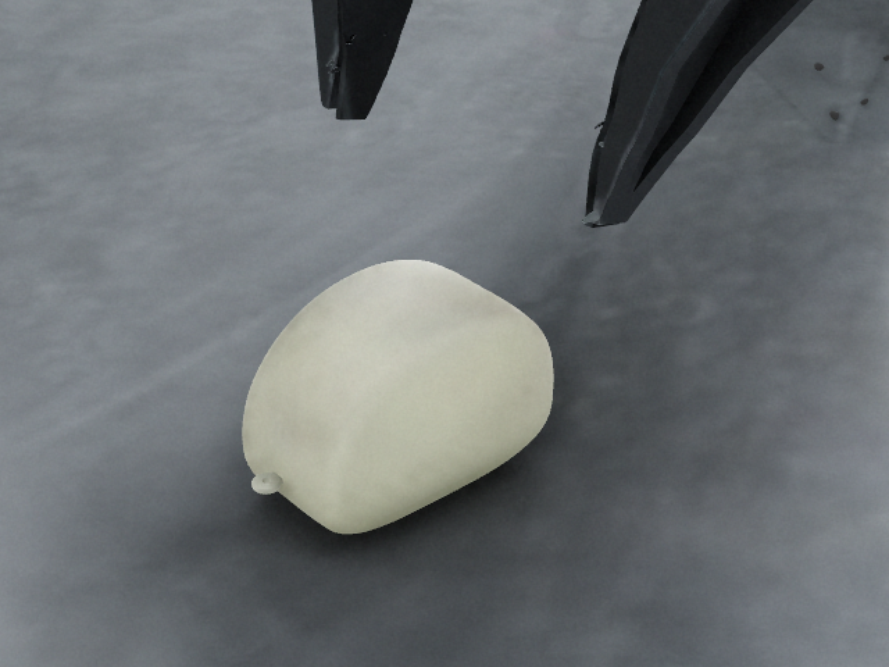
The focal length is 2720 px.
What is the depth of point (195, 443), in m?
0.585
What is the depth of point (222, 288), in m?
0.636
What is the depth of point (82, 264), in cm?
64.5
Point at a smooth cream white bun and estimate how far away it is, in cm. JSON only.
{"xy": [391, 346], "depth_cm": 54.0}
